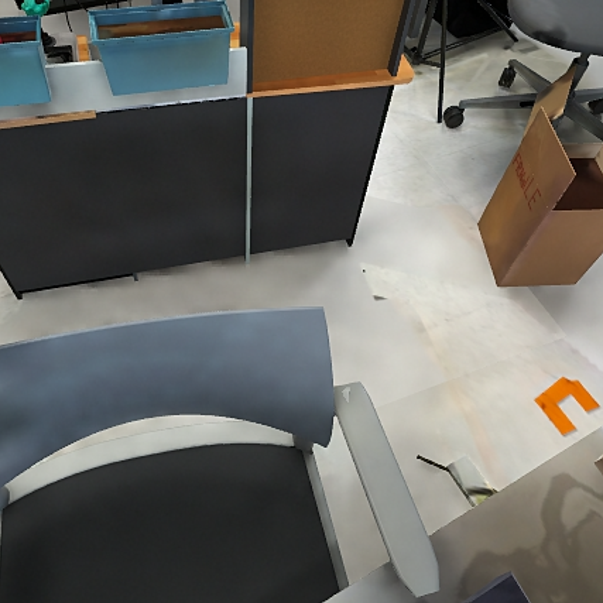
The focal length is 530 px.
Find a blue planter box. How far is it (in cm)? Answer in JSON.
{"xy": [165, 55], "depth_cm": 100.5}
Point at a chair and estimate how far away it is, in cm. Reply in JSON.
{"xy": [144, 541], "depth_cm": 77.6}
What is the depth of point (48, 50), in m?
1.16
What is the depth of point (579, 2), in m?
1.64
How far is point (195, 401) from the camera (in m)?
0.72
